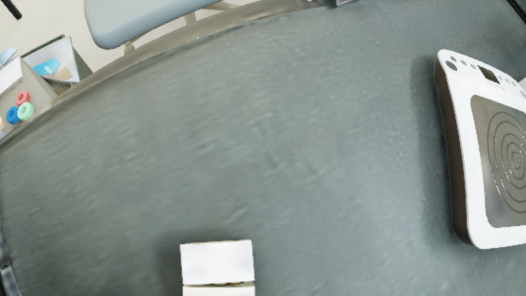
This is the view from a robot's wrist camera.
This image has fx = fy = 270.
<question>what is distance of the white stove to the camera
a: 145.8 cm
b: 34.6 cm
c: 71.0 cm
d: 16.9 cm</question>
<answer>d</answer>
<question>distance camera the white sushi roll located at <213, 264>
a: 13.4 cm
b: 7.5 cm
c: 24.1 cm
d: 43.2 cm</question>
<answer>a</answer>
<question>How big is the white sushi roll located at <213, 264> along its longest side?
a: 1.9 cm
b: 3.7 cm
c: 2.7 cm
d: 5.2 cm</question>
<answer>b</answer>
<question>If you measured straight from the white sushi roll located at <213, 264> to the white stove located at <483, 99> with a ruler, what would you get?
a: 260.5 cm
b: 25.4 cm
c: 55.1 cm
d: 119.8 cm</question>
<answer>b</answer>
